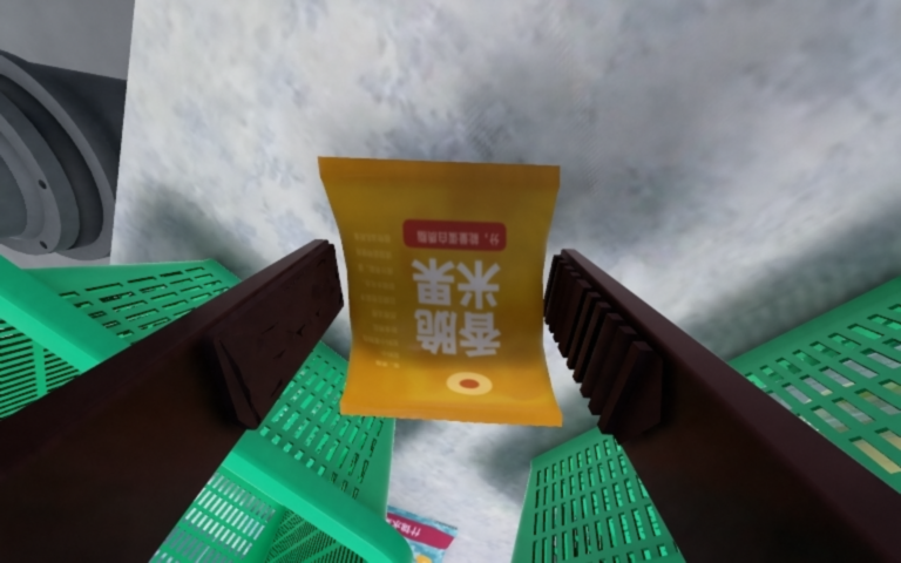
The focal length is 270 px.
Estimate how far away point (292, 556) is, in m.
0.23
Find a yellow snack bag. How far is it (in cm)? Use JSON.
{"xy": [454, 313], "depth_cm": 6.7}
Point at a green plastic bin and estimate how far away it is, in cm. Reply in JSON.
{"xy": [758, 366], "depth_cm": 13.9}
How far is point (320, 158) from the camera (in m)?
0.07
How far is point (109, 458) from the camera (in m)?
0.03
